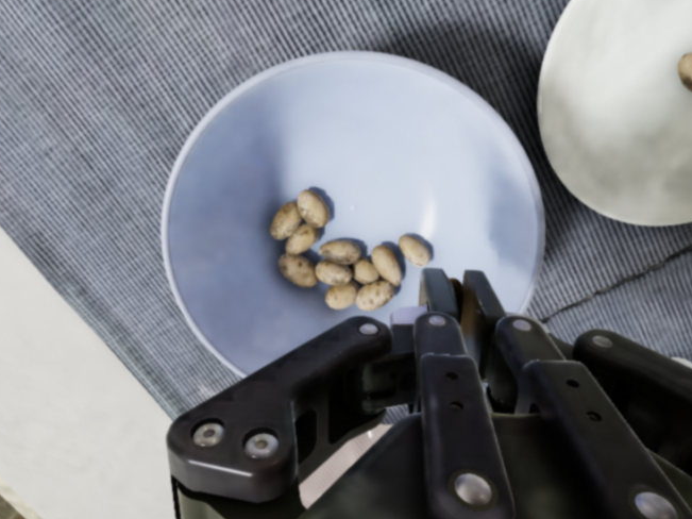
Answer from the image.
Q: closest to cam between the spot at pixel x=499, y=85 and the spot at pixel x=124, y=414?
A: The spot at pixel x=499, y=85.
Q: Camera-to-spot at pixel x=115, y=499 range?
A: 343 millimetres.
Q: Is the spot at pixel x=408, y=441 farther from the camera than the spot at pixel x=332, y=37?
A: No.
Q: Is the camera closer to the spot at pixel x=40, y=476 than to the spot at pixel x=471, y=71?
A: No.
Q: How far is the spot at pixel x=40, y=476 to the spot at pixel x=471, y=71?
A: 384 millimetres.
